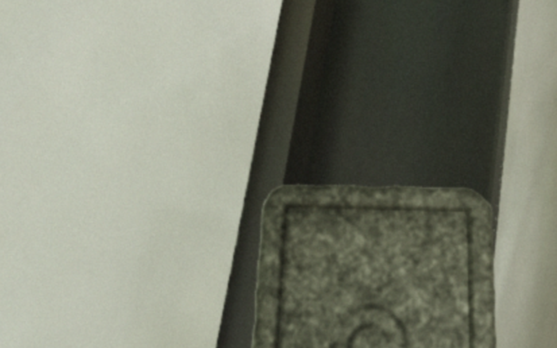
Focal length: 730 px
The distance between the lens and the spot at pixel (x=505, y=219) is 61.9 centimetres.
The distance between the lens and the spot at pixel (x=31, y=55) is 16.3 centimetres.
The distance between the lens and the spot at pixel (x=3, y=235) is 16.1 centimetres.
The distance between the lens and the spot at pixel (x=256, y=46) is 24.3 centimetres.
The distance between the lens and the spot at pixel (x=243, y=331) is 23.6 centimetres.
